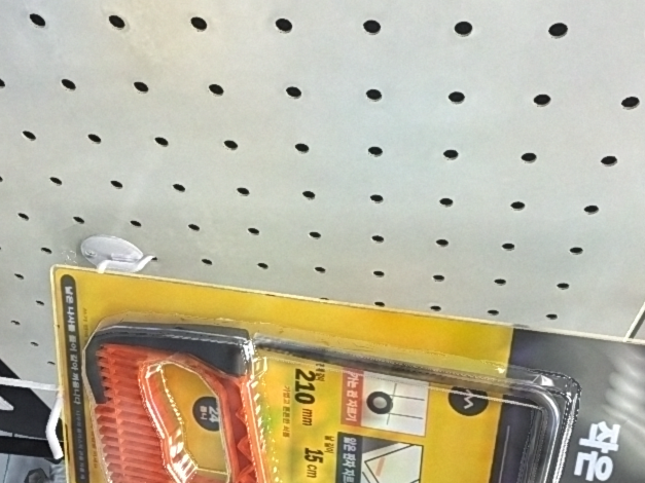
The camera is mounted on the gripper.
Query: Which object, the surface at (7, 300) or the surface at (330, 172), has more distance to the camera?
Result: The surface at (7, 300) is further away.
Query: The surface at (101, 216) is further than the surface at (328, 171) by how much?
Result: 5 centimetres farther.
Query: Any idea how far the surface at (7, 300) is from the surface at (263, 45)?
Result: It's about 27 centimetres.
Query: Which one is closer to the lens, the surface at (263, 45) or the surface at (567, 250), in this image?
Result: It looks like the surface at (263, 45) is nearer.
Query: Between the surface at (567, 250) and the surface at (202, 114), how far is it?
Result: ~17 centimetres
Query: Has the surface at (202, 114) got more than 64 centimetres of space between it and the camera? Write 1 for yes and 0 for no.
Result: 0
